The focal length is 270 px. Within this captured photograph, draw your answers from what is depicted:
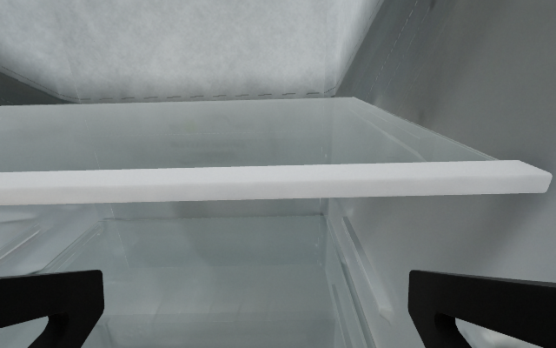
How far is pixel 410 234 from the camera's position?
0.20m

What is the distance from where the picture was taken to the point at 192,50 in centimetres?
42.9

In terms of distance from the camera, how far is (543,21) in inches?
3.87

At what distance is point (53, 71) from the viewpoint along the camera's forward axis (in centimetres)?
42.3

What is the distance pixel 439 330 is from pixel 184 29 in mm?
475

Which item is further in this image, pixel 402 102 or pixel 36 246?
pixel 36 246

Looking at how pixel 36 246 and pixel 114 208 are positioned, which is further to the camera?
pixel 114 208

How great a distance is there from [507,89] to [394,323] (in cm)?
20.4

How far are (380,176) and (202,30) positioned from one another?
0.42 metres

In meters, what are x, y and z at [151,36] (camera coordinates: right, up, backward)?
(-0.198, 0.214, -0.422)

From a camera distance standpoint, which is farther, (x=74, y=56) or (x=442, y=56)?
(x=74, y=56)

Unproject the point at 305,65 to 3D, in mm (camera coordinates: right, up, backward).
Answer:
(45, 176, -438)

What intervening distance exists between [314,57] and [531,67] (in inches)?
14.28

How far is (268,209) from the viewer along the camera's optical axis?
0.54m

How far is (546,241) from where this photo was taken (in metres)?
0.10

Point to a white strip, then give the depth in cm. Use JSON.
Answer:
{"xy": [224, 162], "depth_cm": 12.1}

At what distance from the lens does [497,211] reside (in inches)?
4.78

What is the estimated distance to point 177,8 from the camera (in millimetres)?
407
